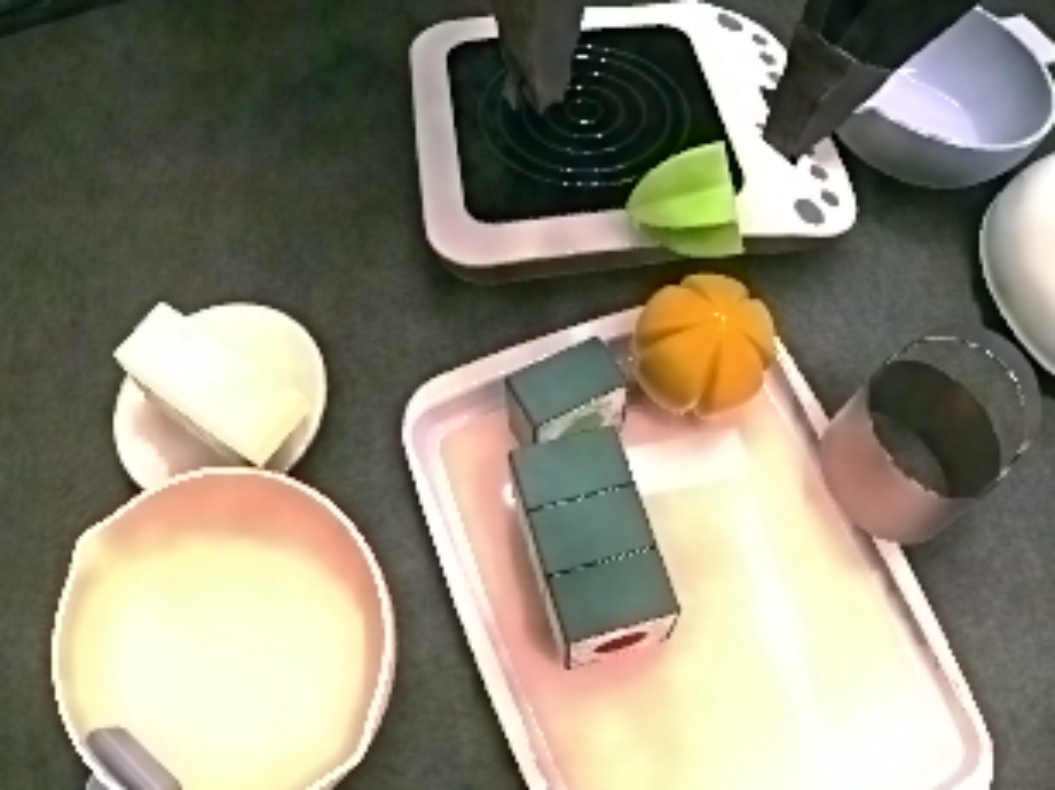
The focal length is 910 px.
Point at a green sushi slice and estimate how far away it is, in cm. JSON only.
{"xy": [558, 530], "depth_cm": 27.5}
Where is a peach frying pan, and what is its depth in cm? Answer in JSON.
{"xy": [238, 599], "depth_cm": 29.1}
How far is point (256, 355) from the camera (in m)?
0.329
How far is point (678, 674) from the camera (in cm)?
29.7
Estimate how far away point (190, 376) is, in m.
0.284
